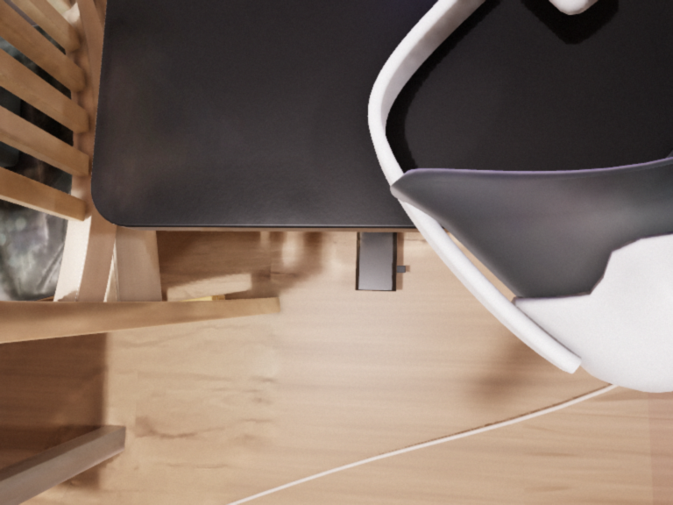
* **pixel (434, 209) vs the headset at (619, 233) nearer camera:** the headset at (619, 233)
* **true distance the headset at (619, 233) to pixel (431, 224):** 66 millimetres
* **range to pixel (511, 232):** 156 millimetres
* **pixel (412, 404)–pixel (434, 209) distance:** 835 millimetres
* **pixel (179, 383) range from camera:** 1028 millimetres
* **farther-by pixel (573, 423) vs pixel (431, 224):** 694 millimetres
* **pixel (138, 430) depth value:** 1035 millimetres
